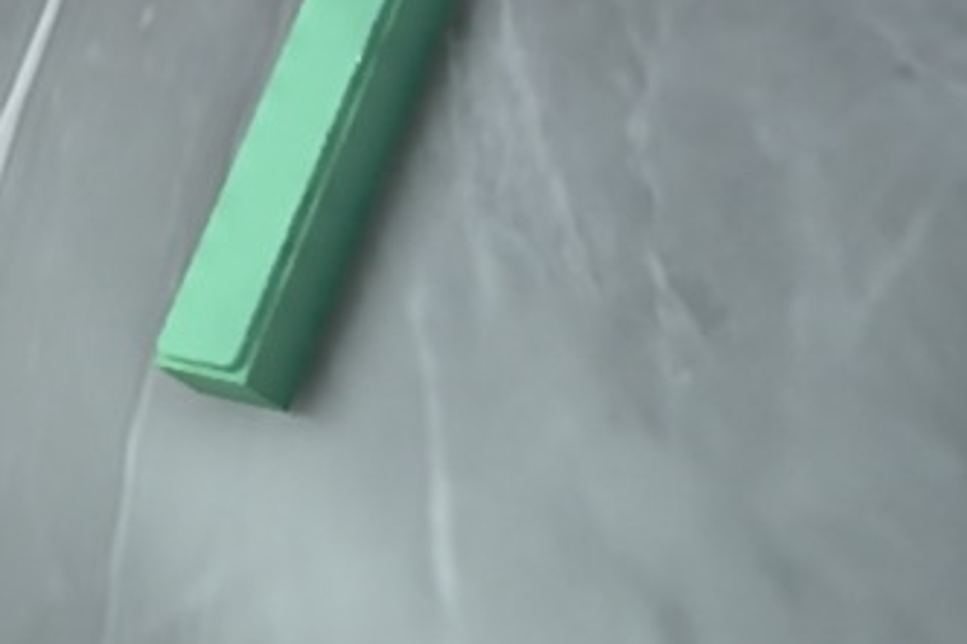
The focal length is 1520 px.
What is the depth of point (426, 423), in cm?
17.7
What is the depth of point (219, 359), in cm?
18.3
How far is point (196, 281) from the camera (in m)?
0.19
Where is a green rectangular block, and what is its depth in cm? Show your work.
Location: (345, 65)
Edge pixels: (245, 138), (378, 192)
Size in pixels = √((378 - 245)² + (192 - 138)²) = 144 px
True size ≈ 1.9 cm
Distance = focal length · true size / size in pixels = 1520 · 1.9 / 144 = 20.1 cm
